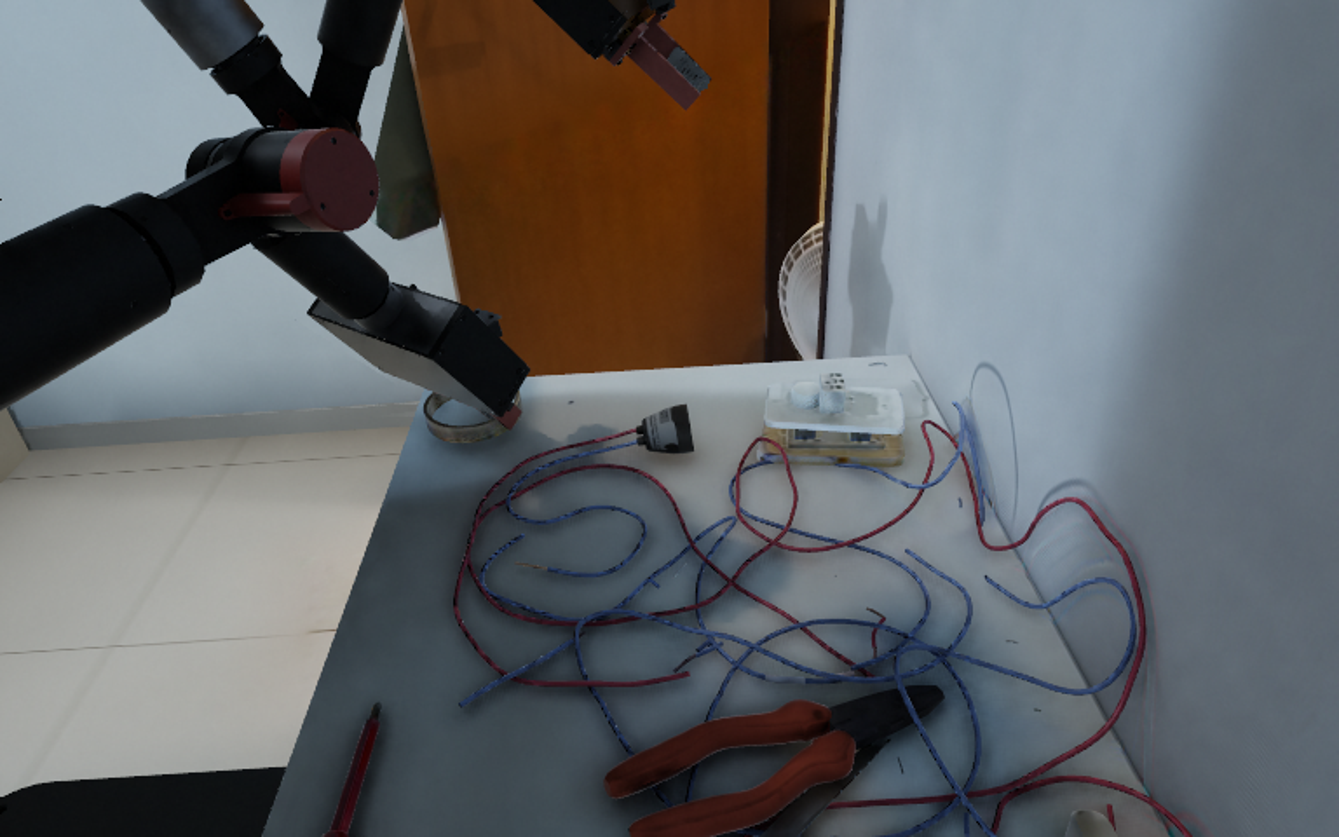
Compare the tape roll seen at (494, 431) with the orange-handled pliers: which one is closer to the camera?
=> The orange-handled pliers.
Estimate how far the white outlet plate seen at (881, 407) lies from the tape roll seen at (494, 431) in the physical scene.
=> 320 millimeters.
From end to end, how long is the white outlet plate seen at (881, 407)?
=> 109 millimeters.
